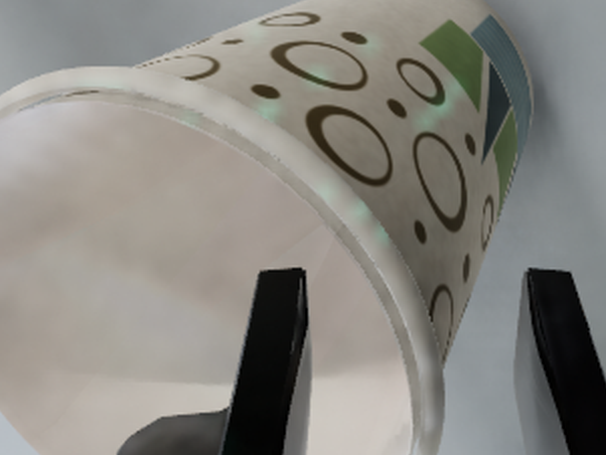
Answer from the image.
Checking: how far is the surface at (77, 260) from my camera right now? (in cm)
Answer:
It's 18.5 centimetres away.
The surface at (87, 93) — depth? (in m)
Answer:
It's about 0.131 metres away.
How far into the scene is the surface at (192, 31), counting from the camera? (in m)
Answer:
That's 0.255 metres.
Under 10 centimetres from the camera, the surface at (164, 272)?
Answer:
No
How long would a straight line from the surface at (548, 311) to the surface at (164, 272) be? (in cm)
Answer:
It comes to 10.2 centimetres.
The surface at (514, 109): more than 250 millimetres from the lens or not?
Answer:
No
